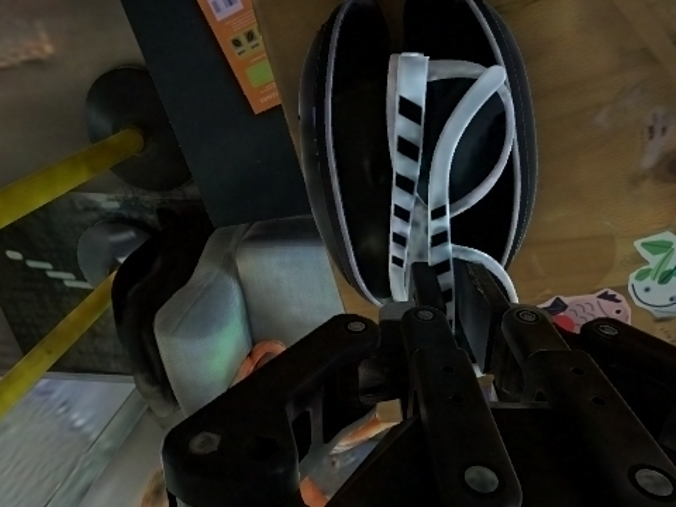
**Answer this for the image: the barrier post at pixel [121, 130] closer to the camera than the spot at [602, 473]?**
no

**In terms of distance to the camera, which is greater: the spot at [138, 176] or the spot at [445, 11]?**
the spot at [138, 176]

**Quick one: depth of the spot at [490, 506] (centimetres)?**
approx. 6.4 centimeters

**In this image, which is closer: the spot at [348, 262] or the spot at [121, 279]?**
the spot at [348, 262]

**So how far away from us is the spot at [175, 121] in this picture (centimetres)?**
approx. 87.1 centimeters

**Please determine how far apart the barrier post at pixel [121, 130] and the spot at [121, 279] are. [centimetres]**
approx. 42.9 centimeters

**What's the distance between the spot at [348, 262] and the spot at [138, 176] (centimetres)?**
approx. 130.1 centimeters

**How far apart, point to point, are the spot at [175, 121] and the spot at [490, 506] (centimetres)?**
approx. 90.8 centimeters

